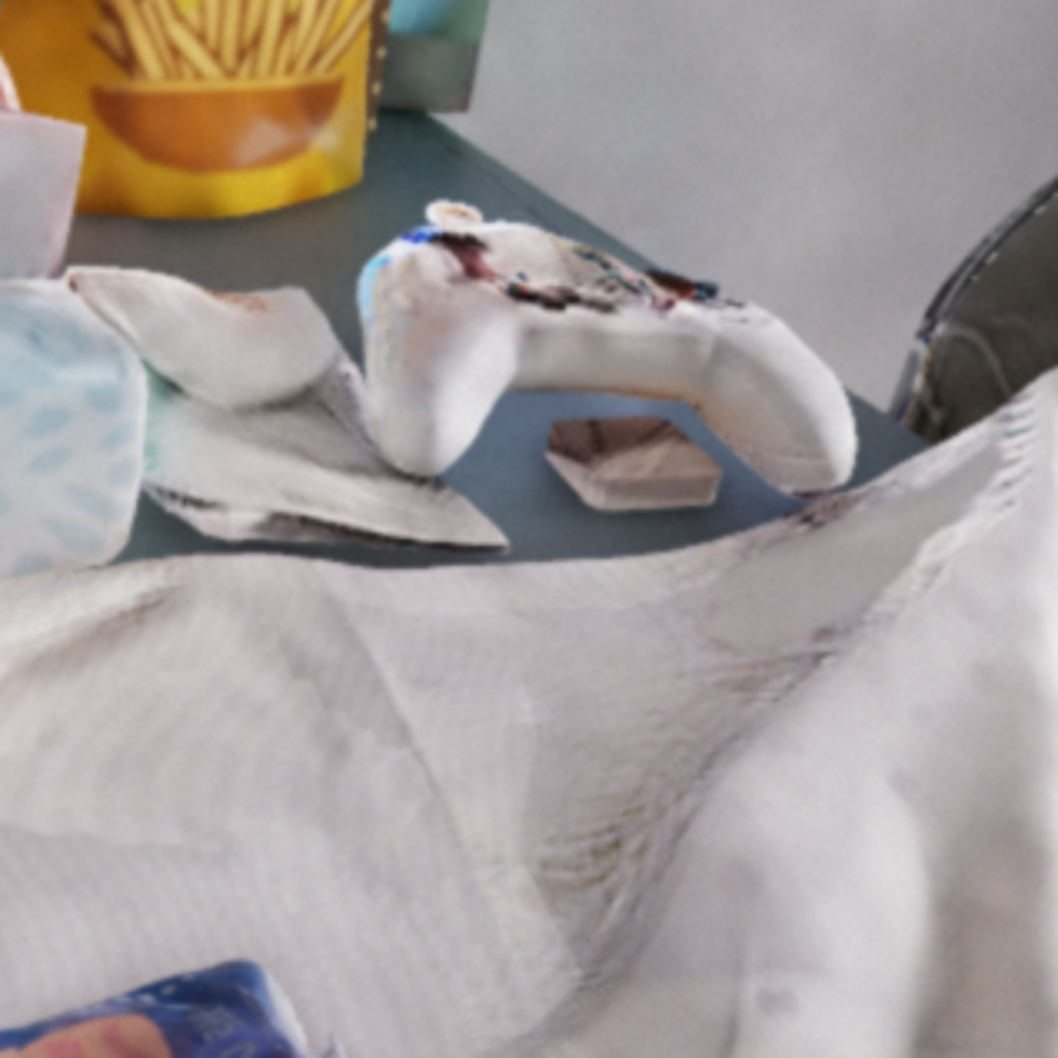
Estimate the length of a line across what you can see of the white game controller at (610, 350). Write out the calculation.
Real span: about 14.6 cm
Endpoints: (362, 334), (824, 365)
Span in the image = sqrt((824 - 362)^2 + (365 - 334)^2) = 463 px
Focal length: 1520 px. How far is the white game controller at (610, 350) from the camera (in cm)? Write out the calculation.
Distance from the camera = focal length * real span / span in the image = 1520 * 14.6 / 463 = 47.9 cm
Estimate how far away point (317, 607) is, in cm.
38.9
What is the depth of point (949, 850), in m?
0.315
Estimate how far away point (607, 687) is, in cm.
35.8
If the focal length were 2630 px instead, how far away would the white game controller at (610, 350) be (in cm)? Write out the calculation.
Distance from the camera = focal length * real span / span in the image = 2630 * 14.6 / 463 = 82.9 cm
